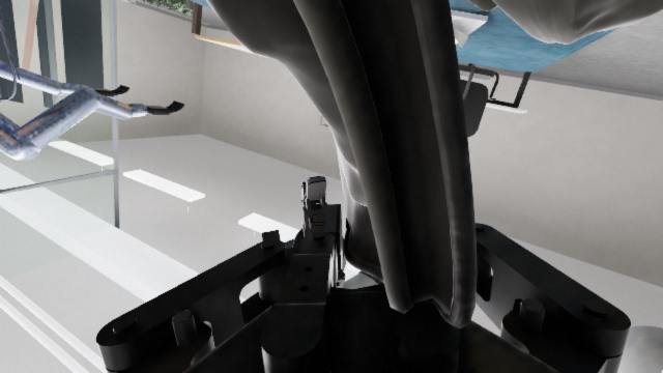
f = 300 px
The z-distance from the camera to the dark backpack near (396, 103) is 3.1 centimeters.
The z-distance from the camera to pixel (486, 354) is 6.3 centimeters.
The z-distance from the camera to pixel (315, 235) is 11.5 centimeters.
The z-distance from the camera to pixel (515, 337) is 7.5 centimeters.
